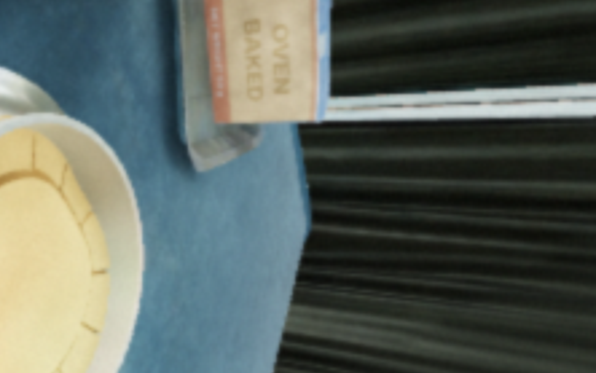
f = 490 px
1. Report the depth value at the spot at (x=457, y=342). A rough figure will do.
approx. 83 centimetres
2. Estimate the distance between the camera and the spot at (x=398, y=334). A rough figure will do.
approx. 85 centimetres
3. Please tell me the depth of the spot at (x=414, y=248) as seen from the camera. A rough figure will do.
approx. 86 centimetres
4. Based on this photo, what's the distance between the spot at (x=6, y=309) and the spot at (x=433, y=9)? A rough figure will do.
approx. 71 centimetres
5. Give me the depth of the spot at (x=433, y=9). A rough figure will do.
approx. 75 centimetres
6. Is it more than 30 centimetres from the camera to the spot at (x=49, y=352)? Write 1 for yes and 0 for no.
0
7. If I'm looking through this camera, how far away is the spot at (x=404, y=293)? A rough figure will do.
approx. 85 centimetres
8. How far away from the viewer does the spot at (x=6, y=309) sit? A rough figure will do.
approx. 14 centimetres
